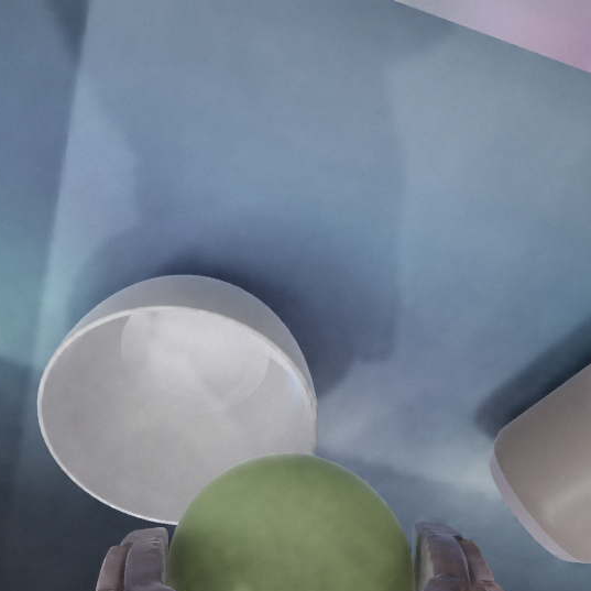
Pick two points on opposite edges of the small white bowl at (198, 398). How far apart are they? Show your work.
True size ~ 10.5 cm
Edge pixels: (52, 456), (291, 334)
Size in pixels = sqrt((291 - 52)**2 + (456 - 334)**2) = 268 px
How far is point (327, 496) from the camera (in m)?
0.17
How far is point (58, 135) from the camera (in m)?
0.24
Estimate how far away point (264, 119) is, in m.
0.23
